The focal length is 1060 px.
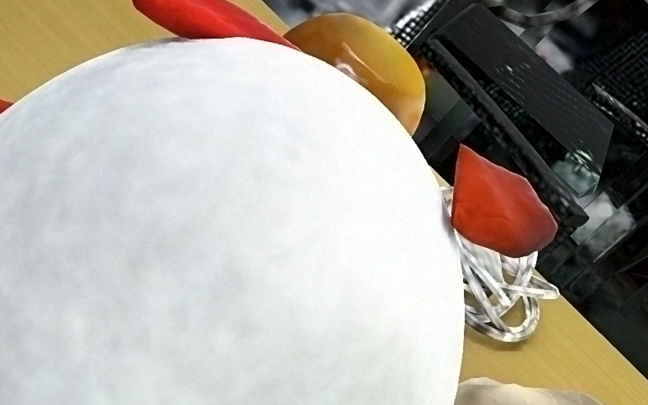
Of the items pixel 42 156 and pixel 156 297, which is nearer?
pixel 156 297

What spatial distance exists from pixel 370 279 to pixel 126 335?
0.052m

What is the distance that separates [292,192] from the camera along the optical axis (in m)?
0.220

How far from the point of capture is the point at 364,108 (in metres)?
0.250

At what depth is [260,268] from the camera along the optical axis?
215 mm

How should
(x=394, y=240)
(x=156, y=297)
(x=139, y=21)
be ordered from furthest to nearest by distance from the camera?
(x=139, y=21) > (x=394, y=240) > (x=156, y=297)

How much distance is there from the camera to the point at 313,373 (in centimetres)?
21.9

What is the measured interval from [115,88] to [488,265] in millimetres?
498

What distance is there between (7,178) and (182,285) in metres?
0.053

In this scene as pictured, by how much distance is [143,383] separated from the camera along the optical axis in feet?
0.700

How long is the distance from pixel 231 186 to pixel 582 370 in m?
0.570

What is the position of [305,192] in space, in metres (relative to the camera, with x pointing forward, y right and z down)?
(0.222, -0.004, -0.002)

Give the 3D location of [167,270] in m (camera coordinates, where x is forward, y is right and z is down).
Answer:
(0.213, -0.031, 0.014)

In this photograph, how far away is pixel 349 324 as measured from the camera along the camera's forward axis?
0.222 meters

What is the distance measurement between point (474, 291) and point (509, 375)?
5.7cm

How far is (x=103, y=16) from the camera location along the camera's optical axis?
2.147 ft

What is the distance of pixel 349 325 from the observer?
0.730 feet

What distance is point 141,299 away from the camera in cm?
21.3

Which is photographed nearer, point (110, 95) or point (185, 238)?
point (185, 238)

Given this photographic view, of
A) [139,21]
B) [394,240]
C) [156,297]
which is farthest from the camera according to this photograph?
[139,21]

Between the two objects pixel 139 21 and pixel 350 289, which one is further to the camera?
pixel 139 21

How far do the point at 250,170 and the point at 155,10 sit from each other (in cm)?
5.4

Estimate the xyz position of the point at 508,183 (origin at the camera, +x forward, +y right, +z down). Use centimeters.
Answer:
(28.2, 4.9, -0.5)
